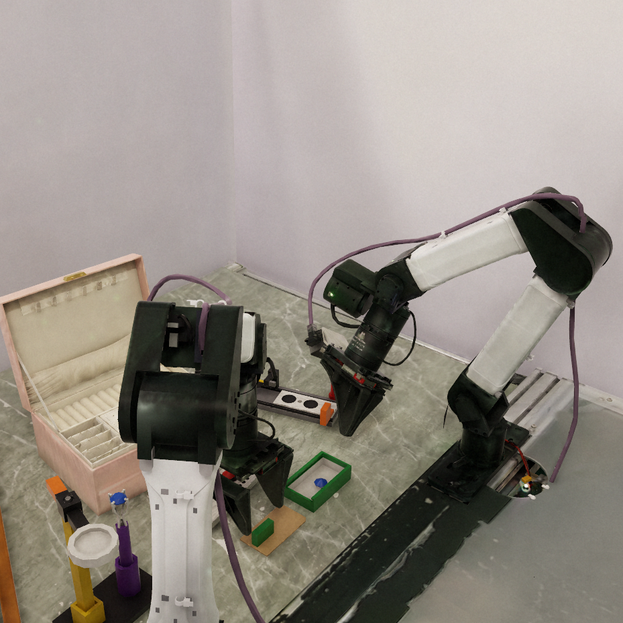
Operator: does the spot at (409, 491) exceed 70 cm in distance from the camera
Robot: yep
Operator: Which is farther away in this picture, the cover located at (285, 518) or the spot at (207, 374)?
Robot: the cover located at (285, 518)
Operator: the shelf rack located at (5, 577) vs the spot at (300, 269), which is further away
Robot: the spot at (300, 269)
